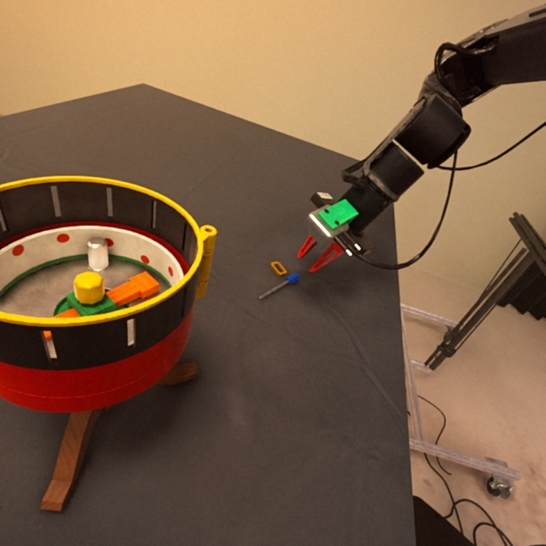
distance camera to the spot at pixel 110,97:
951 mm.
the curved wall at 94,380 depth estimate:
190 mm.
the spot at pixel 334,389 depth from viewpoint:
408 mm.
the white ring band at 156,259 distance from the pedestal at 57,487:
194 mm.
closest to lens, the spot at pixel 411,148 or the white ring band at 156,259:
The white ring band at 156,259.
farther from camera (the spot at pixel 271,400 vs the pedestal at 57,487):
The spot at pixel 271,400.
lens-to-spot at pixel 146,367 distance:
210 mm.
